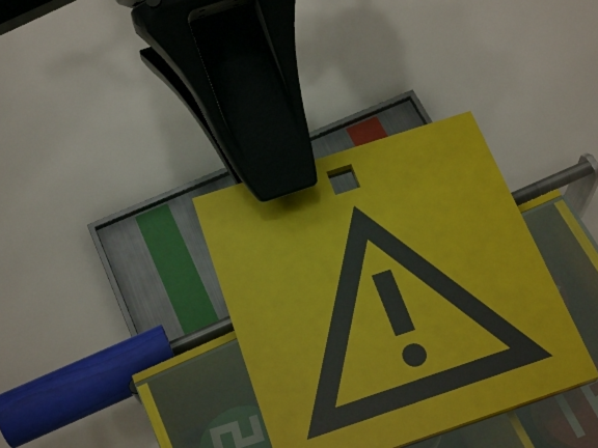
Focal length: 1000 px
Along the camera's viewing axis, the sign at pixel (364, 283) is thirty-four centimetres out.
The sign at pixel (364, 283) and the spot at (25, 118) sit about twenty-three centimetres from each other.
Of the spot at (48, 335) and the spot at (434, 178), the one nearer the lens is the spot at (434, 178).
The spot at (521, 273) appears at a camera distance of thirty-four centimetres.
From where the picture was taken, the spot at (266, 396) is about thirty-two centimetres away.
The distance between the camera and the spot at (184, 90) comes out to thirty-eight centimetres.
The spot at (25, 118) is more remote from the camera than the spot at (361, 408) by seventeen centimetres.
